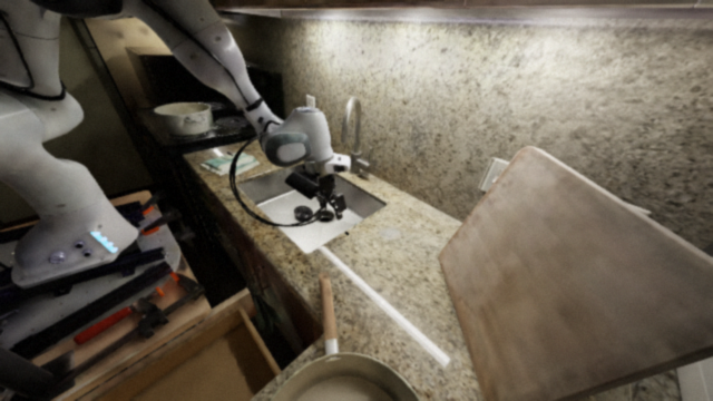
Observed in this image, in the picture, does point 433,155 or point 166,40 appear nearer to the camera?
point 166,40

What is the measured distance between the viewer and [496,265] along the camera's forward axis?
0.472 m

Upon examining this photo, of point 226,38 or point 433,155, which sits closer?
point 226,38

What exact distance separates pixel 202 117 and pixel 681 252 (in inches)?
59.18

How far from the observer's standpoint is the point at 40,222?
20.32 inches

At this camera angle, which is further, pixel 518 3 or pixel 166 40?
pixel 166 40

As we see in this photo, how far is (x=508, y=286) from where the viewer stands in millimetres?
431

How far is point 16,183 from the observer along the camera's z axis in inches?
17.46

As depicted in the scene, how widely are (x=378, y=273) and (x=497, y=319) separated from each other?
0.290 m

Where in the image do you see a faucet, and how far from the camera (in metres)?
(358, 114), 0.920 metres

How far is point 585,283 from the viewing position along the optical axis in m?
0.316

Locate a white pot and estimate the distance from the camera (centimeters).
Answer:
(194, 124), 113.1 centimeters

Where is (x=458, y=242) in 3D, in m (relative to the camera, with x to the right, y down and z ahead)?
(0.276, 0.113, 0.614)

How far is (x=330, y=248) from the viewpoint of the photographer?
695 millimetres

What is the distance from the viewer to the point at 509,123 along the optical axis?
0.627 metres

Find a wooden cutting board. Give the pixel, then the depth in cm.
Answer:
(583, 281), 31.9 cm

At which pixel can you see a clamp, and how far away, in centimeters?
[192,286], 56.2 centimeters

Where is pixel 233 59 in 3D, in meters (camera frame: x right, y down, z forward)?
(-0.236, -0.270, 0.435)

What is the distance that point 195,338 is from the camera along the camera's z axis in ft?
1.760

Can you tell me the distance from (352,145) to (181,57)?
0.762 metres

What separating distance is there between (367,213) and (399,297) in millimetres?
490
